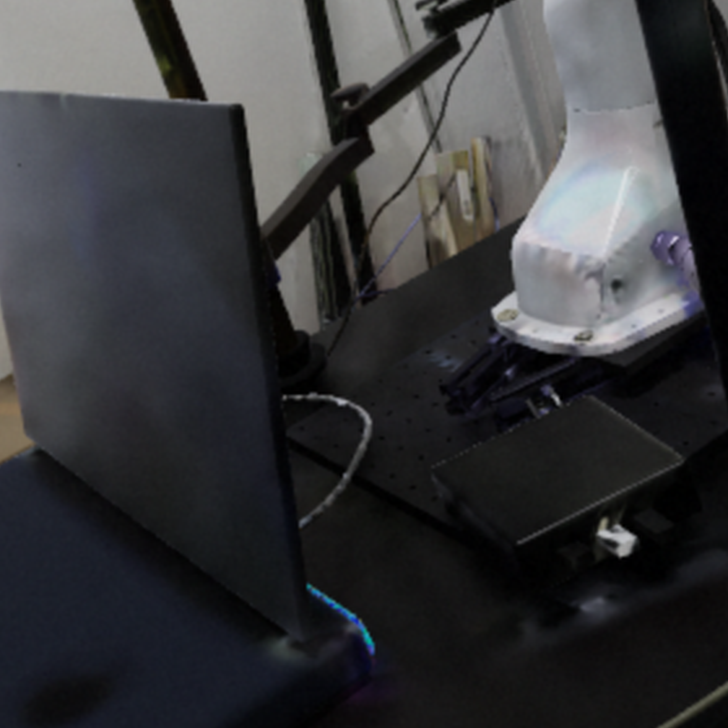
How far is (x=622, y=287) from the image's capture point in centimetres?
87.9

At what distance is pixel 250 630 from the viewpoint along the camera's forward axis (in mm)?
720

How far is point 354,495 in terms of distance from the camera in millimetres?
889

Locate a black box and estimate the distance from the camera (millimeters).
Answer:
[612,500], 704 millimeters

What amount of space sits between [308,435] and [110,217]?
27.7 centimetres

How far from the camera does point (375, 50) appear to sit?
2.118 meters

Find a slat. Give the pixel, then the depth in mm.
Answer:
(453,232), 2083 mm

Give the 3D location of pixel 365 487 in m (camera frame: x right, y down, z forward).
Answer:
(0.001, 0.085, 0.888)

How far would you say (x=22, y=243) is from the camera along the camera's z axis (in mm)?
914

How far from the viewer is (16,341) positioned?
99.7cm

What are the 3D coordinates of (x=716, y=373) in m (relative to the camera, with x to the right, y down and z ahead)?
(0.236, 0.006, 0.858)

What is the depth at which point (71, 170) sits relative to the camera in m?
0.785

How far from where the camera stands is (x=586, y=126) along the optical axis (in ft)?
2.960

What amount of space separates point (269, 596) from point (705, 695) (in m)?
0.233
